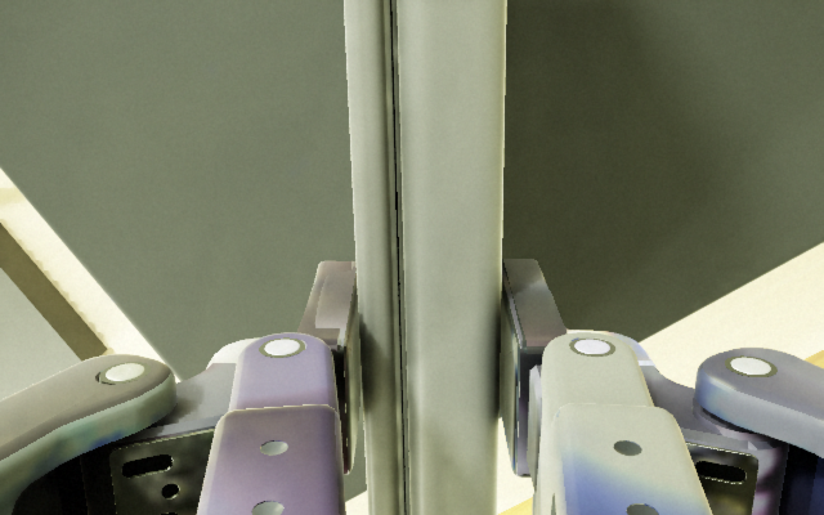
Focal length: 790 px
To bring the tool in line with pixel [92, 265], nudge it left.
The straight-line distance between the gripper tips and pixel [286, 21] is 247 millimeters.
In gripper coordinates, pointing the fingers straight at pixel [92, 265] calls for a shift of 168 millimeters left and 76 millimeters down.
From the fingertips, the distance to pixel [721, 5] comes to 258 millimeters.
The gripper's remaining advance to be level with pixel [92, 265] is 249 millimeters.
